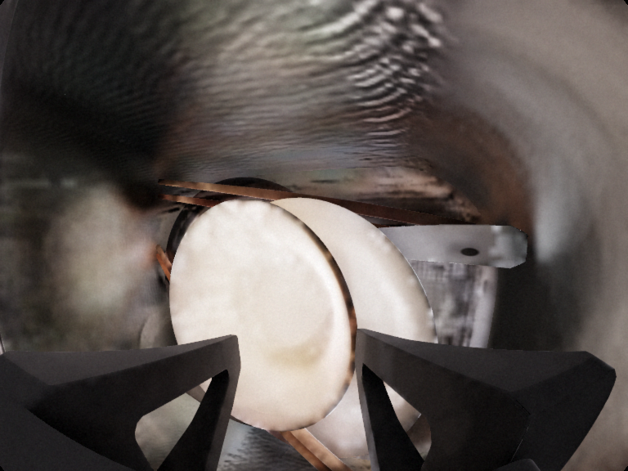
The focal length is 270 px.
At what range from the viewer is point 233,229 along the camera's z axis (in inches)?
5.35

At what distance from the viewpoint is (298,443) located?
12.6 cm

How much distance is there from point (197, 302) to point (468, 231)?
0.15m

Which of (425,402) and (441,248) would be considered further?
(441,248)

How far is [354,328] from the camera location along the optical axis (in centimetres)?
9.1

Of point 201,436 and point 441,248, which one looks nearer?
point 201,436

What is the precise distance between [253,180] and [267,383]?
0.415 ft

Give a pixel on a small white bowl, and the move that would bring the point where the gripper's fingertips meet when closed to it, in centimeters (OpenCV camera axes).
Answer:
(289, 284), offset (-0.8, -1.2, 6.5)

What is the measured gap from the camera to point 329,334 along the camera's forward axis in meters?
0.14

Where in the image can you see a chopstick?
(370, 212)

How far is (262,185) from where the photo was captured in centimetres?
17.0

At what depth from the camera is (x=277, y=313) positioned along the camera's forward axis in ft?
0.52

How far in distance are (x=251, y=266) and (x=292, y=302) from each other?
0.109 ft

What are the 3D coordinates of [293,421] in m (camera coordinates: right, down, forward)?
(-0.010, 0.087, 0.105)

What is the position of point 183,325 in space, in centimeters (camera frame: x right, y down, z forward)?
(-8.0, 5.5, 14.5)

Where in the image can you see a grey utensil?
[511, 244]

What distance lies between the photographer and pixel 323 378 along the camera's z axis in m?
0.11

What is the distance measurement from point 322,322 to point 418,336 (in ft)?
0.18

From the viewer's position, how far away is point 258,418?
115 millimetres

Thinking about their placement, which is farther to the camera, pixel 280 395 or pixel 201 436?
pixel 280 395
